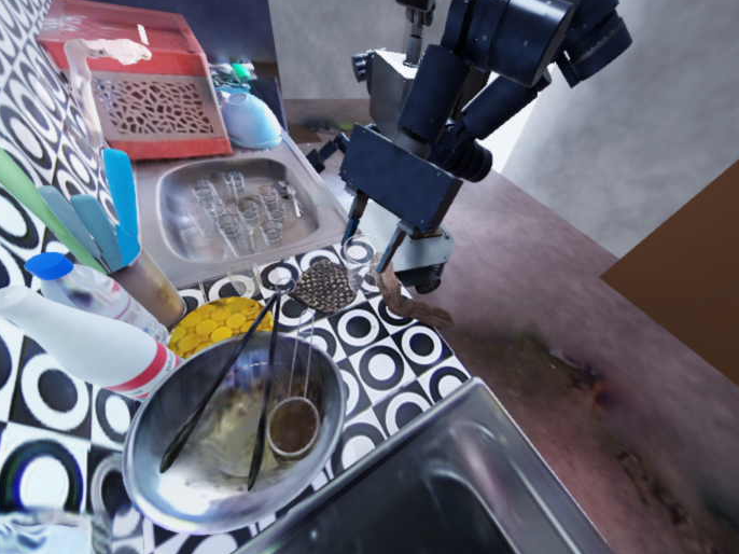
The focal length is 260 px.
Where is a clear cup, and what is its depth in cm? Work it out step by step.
Position in the image: (364, 250)
Opposite edges: (354, 290), (368, 234)
Apparent size = sqrt((368 - 354)^2 + (290 - 234)^2) = 58 px
Real size ≈ 10.1 cm
Distance = focal length * real size / apparent size = 260 * 10.1 / 58 = 45.3 cm
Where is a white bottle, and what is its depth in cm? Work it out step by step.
Position in the image: (130, 349)
Opposite edges: (81, 380), (104, 316)
Apparent size = sqrt((104 - 81)^2 + (380 - 316)^2) = 68 px
Real size ≈ 7.6 cm
Distance = focal length * real size / apparent size = 260 * 7.6 / 68 = 29.1 cm
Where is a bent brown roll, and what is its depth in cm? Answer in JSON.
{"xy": [419, 312], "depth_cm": 56.8}
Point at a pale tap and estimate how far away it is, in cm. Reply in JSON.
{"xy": [112, 50], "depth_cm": 50.1}
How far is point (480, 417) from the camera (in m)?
0.377
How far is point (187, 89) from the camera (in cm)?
71.8
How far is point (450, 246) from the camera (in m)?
1.387
